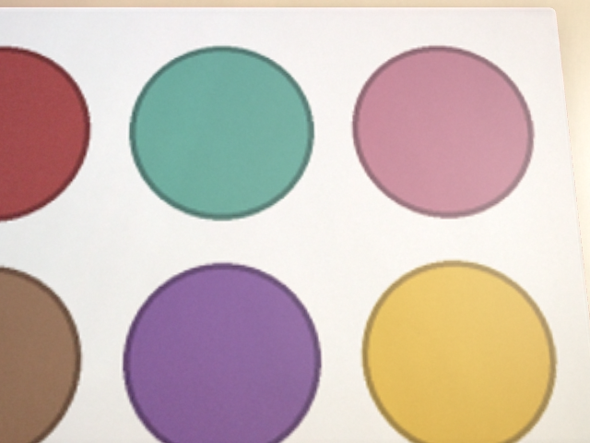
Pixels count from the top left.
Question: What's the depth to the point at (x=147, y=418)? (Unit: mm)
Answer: 95 millimetres

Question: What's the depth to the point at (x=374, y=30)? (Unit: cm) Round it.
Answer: 11 centimetres

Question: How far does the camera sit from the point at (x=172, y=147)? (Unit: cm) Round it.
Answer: 10 centimetres

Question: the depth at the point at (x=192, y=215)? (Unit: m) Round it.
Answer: 0.10 metres

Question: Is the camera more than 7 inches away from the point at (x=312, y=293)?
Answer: no

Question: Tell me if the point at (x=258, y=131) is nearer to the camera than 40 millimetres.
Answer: no

